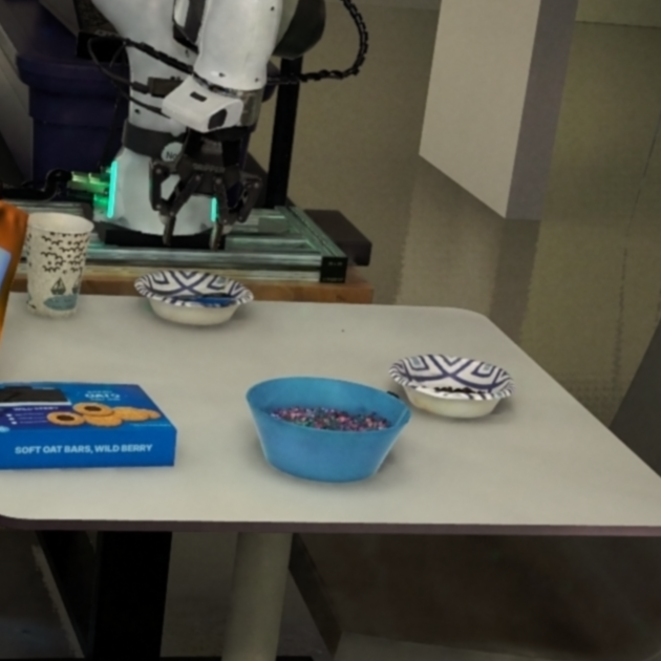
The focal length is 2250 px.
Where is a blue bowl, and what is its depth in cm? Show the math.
Pixel: (292, 444)
Edge pixels: (254, 422), (397, 438)
Apparent size = sqrt((397 - 254)^2 + (438 - 422)^2) = 144 px
Actual size: about 15.0 cm
Distance = focal length * actual size / apparent size = 2250 * 15.0 / 144 = 234.4 cm
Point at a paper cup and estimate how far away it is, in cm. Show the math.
Pixel: (60, 275)
Edge pixels: (47, 316), (62, 213)
Apparent size = sqrt((62 - 47)^2 + (316 - 213)^2) = 104 px
Actual size: about 13.6 cm
Distance = focal length * actual size / apparent size = 2250 * 13.6 / 104 = 294.2 cm
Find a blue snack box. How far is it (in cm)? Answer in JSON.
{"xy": [89, 429], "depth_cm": 231.2}
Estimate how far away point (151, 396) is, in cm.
256.0
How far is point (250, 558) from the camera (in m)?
2.636
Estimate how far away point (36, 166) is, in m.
3.357
